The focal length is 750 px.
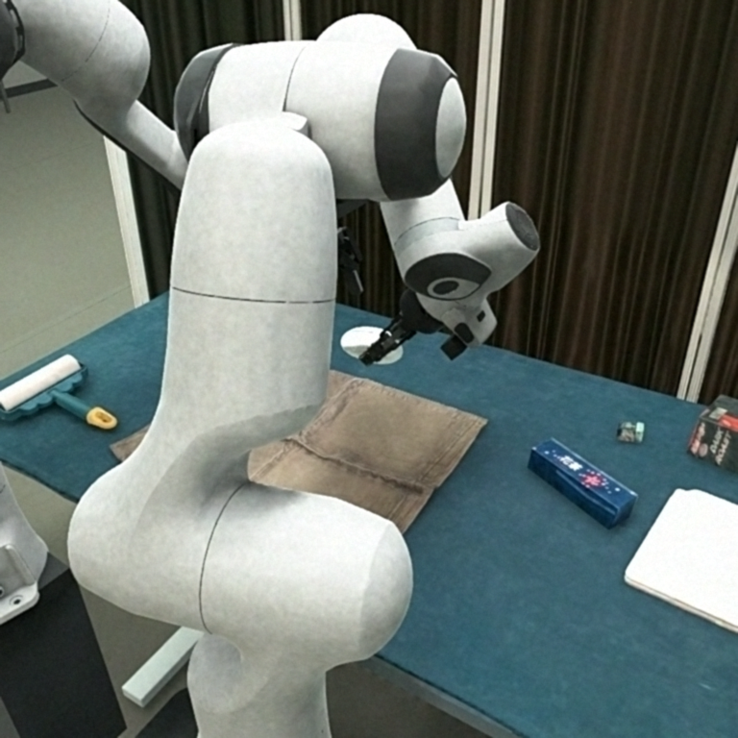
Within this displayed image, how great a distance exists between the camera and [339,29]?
23.56 inches

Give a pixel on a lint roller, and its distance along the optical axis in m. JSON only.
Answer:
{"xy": [59, 379], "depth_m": 1.348}

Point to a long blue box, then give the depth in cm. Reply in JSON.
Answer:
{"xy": [608, 505], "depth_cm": 103.2}

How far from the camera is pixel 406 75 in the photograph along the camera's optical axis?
48.8 cm

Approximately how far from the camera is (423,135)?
48.9 centimetres

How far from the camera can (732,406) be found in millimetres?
1159

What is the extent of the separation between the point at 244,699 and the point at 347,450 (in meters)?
0.667

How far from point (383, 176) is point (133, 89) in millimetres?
444

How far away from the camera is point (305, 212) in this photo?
457 mm

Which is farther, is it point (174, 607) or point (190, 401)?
point (174, 607)

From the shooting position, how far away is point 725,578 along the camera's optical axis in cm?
95.2

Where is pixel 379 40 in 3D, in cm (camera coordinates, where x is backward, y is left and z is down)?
(-58.6, -0.8, -25.8)

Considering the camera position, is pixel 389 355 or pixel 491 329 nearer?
pixel 491 329

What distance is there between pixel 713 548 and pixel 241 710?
2.332 feet

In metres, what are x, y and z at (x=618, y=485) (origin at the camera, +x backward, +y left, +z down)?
(-1.058, -0.354, 0.166)

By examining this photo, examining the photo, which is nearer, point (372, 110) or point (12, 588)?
point (372, 110)

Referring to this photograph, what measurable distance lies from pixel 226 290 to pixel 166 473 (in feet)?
0.419

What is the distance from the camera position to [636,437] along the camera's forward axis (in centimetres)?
119.3

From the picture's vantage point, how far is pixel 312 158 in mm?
463
